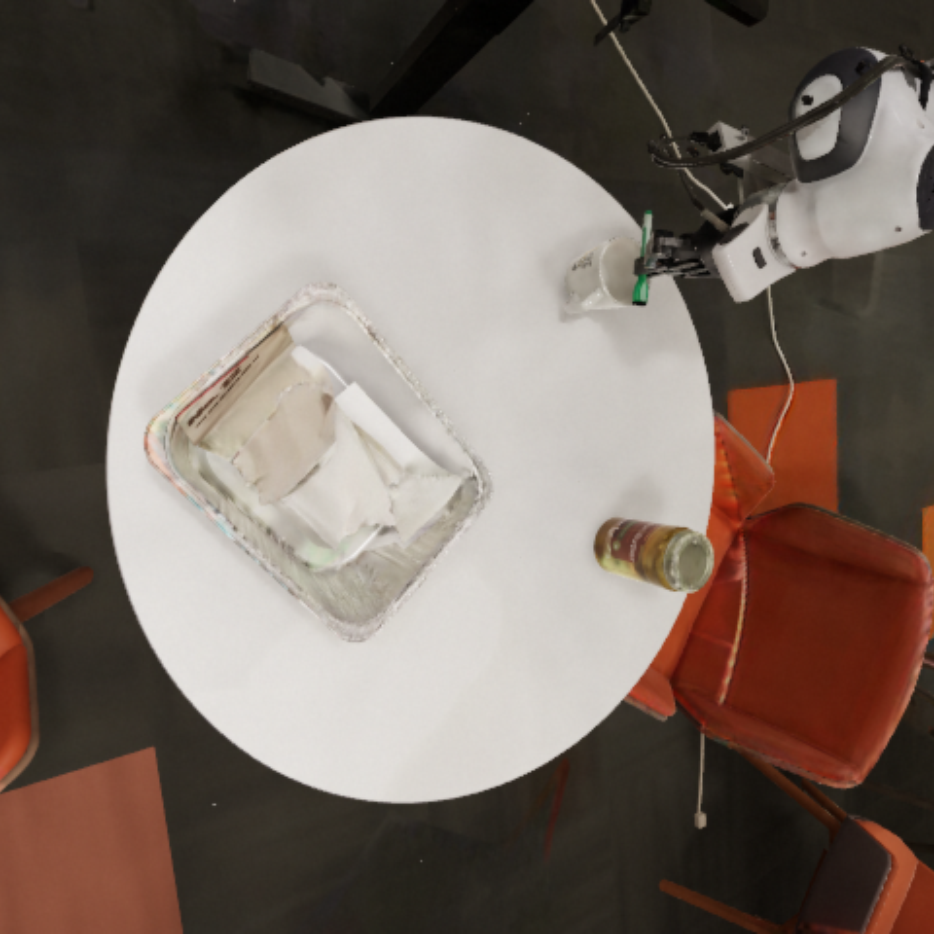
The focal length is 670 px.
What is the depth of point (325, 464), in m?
0.763
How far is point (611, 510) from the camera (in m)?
1.025
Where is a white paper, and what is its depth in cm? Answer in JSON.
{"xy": [360, 491], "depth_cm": 78.0}
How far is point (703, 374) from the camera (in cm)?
110.8
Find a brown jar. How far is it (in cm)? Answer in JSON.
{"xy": [619, 536], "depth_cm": 96.2}
